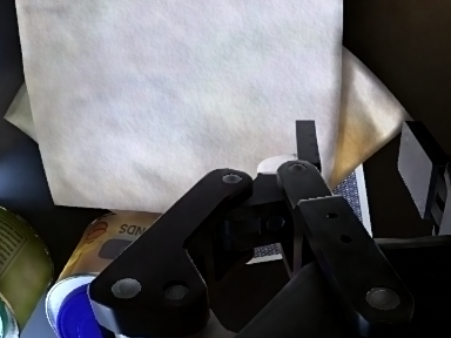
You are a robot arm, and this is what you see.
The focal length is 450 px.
How should I move, left or right, to get my gripper in line with the napkin @ 369,110?
a) left b) right
b)

I need the approach-axis distance from the fingertips to the spot at 363,94.
a) 5.6 centimetres b) 9.9 centimetres c) 17.3 centimetres
a)

The spot at 135,170: how do the jaws need to move on all three axes to get there?
a) 10.9 centimetres to the left, 4.2 centimetres down and 5.2 centimetres forward b) 10.9 centimetres to the right, 4.2 centimetres up and 5.2 centimetres forward c) 10.9 centimetres to the right, 4.2 centimetres down and 5.2 centimetres forward d) 10.9 centimetres to the left, 4.2 centimetres up and 5.2 centimetres forward
a)

Is the spot at 166,33 less than 5.8 centimetres away from the gripper tips or not?
a) No b) Yes
a)

Along the approach axis only, how far from the fingertips to the napkin @ 369,110?
a) 8.5 centimetres b) 3.7 centimetres c) 5.6 centimetres d) 12.9 centimetres
c)

